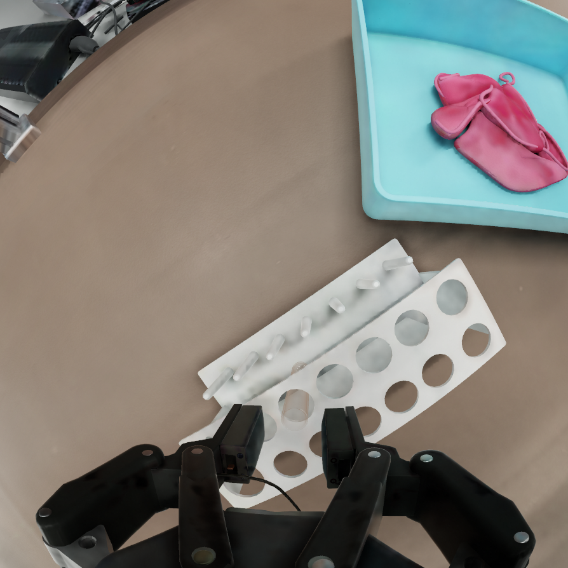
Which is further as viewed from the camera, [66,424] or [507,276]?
[66,424]

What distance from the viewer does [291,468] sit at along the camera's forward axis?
0.280 meters

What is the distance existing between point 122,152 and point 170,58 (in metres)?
0.127

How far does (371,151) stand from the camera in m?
0.176

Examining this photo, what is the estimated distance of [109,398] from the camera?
0.297m

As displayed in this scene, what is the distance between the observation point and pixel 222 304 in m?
0.284

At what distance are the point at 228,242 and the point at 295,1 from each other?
1.013ft

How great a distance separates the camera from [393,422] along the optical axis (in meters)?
0.178

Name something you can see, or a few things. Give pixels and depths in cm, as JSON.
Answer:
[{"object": "white test tube rack", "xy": [384, 313], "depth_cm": 17.8}, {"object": "glass test tube", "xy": [295, 402], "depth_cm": 17.0}, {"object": "pink rag", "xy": [495, 135], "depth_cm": 23.6}]

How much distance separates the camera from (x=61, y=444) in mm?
306

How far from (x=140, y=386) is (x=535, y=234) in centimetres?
44.2

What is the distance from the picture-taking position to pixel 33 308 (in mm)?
307

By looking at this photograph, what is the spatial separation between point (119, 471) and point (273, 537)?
0.057m

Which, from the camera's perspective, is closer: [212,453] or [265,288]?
[212,453]

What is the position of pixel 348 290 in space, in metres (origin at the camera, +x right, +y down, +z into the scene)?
(0.055, 0.005, 0.266)

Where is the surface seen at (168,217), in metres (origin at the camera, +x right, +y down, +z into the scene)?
(-0.112, -0.064, 0.288)

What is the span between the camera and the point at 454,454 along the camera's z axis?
26.5cm

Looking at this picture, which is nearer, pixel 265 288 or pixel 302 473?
pixel 302 473
